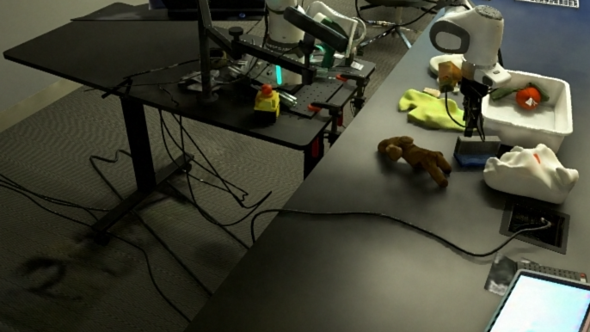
The physical width of the white plastic bag at (x=540, y=178) comes out to 0.5 ft.
The object referred to as the white plastic bag at (x=540, y=178) is roughly 0.8 ft long.
